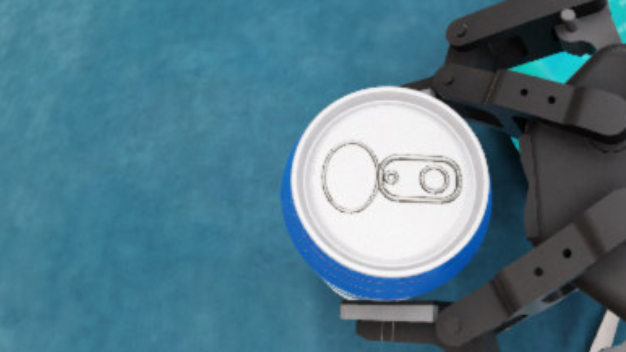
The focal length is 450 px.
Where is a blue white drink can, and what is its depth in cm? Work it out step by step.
Location: (427, 182)
Edges: (339, 99), (434, 288)
Apparent size = sqrt((434 - 339)^2 + (288 - 99)^2) = 212 px
Physical size ≈ 6.0 cm
Depth = focal length * physical size / apparent size = 450 * 6.0 / 212 = 12.7 cm
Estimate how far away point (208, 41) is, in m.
0.288
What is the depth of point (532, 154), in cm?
12.1
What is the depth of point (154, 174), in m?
0.266
